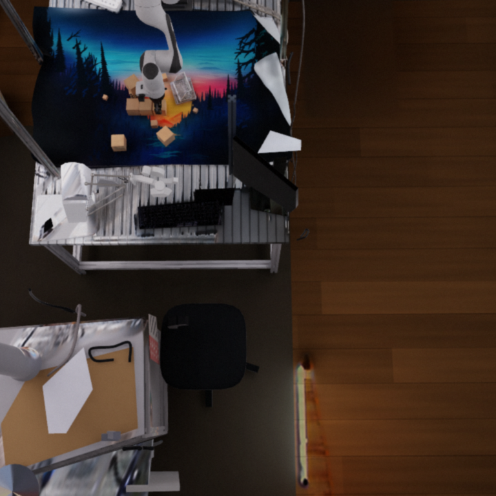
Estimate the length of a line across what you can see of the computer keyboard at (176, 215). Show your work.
Real size ≈ 37.3 cm
Endpoints: (138, 219), (219, 212)
Apparent size = sqrt((219 - 138)^2 + (219 - 212)^2) = 81 px
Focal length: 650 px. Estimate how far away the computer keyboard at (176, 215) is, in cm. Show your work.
Distance = focal length * real size / apparent size = 650 * 37.3 / 81 = 299.3 cm
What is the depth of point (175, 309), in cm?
317.5
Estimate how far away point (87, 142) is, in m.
3.100
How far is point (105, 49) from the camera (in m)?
3.226
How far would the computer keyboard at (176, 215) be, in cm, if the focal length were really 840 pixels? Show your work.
Distance = focal length * real size / apparent size = 840 * 37.3 / 81 = 386.8 cm
